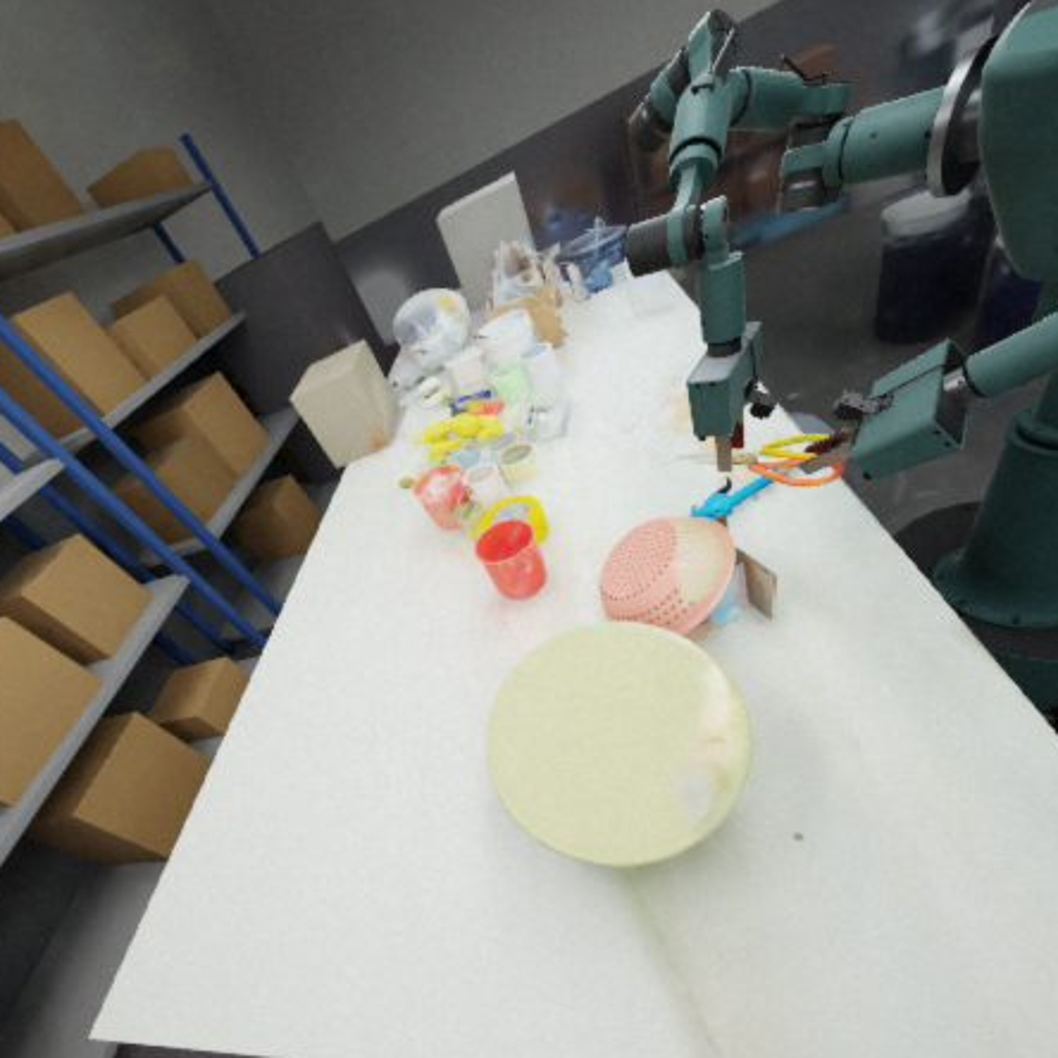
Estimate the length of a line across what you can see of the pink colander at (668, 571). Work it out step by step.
Real size ≈ 19.0 cm
Edges: (605, 559), (729, 584)
Size in the image = √((729 - 605)² + (584 - 559)²) = 126 px
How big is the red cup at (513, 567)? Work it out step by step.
Real size ≈ 15.1 cm
Edges: (498, 524), (524, 597)
Size in the image = √((524 - 498)² + (597 - 524)²) = 77 px
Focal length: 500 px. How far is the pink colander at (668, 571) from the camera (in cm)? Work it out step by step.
Distance = focal length × real size / size in the image = 500 × 19.0 / 126 = 75.4 cm
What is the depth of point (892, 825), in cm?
51.1
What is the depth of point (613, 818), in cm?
52.1
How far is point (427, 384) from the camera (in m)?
1.851
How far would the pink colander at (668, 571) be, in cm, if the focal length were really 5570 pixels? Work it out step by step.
Distance = focal length × real size / size in the image = 5570 × 19.0 / 126 = 839.9 cm
